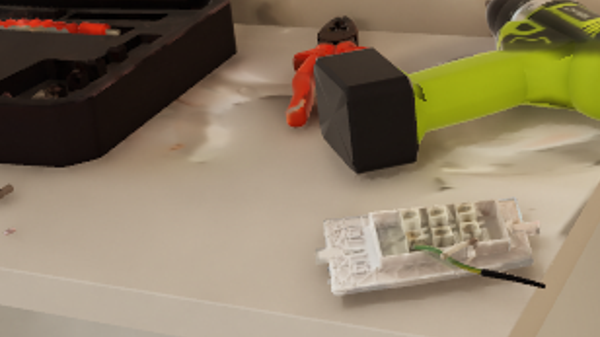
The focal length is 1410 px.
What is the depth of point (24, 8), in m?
1.178
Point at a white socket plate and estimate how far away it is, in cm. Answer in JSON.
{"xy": [419, 246], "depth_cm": 73.6}
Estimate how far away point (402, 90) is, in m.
0.855
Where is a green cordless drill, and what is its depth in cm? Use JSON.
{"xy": [546, 65], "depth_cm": 89.8}
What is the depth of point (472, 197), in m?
0.833
